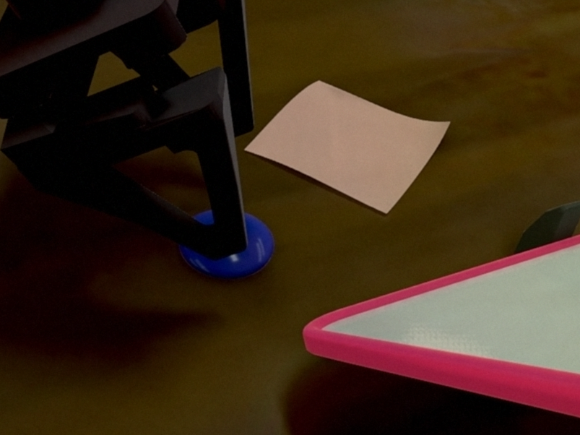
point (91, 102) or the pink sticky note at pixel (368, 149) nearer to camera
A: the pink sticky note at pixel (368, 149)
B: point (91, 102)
B
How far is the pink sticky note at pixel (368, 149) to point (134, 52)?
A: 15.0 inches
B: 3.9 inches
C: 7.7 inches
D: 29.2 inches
C
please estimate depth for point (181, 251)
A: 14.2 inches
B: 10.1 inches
A
